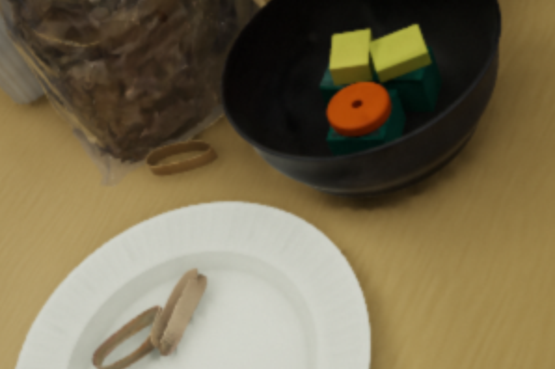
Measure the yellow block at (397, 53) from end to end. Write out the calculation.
True size ≈ 3.1 cm
Endpoints: (374, 62), (424, 43)
Size in the image = √((424 − 374)² + (62 − 43)²) = 53 px
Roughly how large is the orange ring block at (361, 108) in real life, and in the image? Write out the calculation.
True size ≈ 3.9 cm
Endpoints: (328, 120), (390, 99)
Size in the image = √((390 − 328)² + (120 − 99)²) = 65 px
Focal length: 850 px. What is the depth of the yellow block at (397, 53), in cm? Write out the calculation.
Depth = focal length × true size ÷ size in the image = 850 × 3.1 ÷ 53 = 49.7 cm
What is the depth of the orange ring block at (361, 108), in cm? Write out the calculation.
Depth = focal length × true size ÷ size in the image = 850 × 3.9 ÷ 65 = 51.0 cm
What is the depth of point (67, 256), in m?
0.609
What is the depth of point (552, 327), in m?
0.436
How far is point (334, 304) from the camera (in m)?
0.477
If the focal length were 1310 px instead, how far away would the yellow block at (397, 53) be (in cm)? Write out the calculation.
Depth = focal length × true size ÷ size in the image = 1310 × 3.1 ÷ 53 = 76.6 cm
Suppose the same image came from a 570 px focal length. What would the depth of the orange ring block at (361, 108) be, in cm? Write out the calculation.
Depth = focal length × true size ÷ size in the image = 570 × 3.9 ÷ 65 = 34.2 cm
